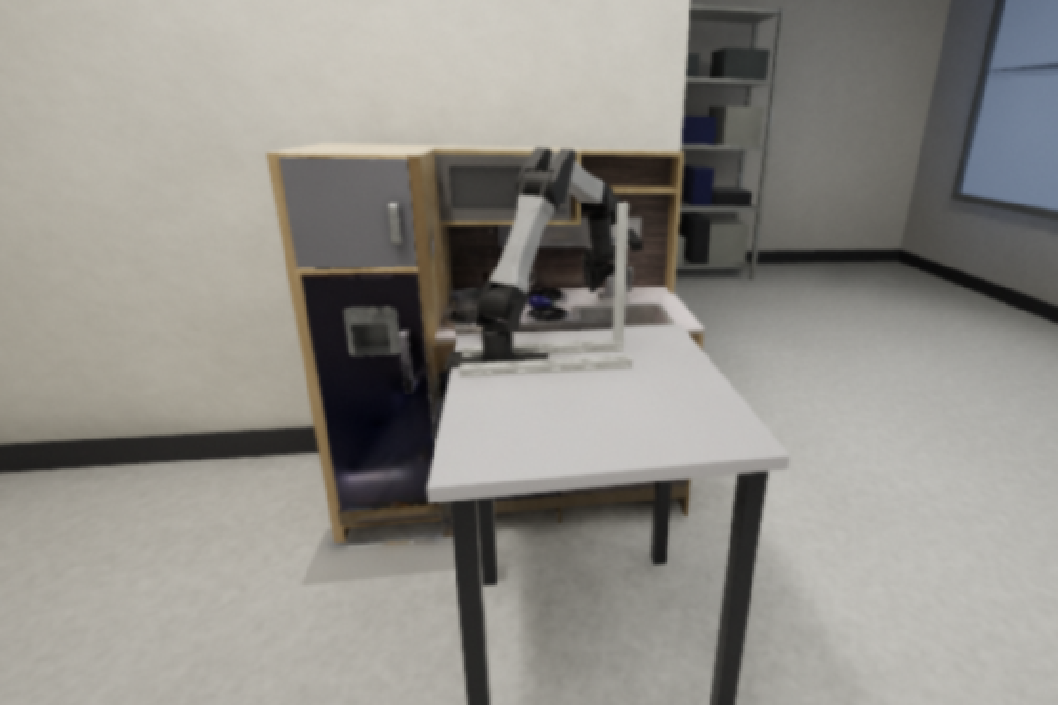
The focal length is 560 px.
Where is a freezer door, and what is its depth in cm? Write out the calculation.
Pixel: (342, 213)
Edges: (288, 213), (412, 210)
Size in the image = sqrt((412 - 288)^2 + (213 - 210)^2) = 124 px
Real size ≈ 25.8 cm
Distance from the camera = focal length * real size / size in the image = 560 * 25.8 / 124 = 116.5 cm
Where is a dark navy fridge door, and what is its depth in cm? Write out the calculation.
Pixel: (375, 323)
Edges: (321, 395), (429, 385)
Size in the image = sqrt((429 - 321)^2 + (395 - 385)^2) = 108 px
Real size ≈ 25.6 cm
Distance from the camera = focal length * real size / size in the image = 560 * 25.6 / 108 = 132.7 cm
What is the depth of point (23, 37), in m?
1.409
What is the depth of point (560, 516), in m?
1.597
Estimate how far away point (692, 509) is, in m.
1.682
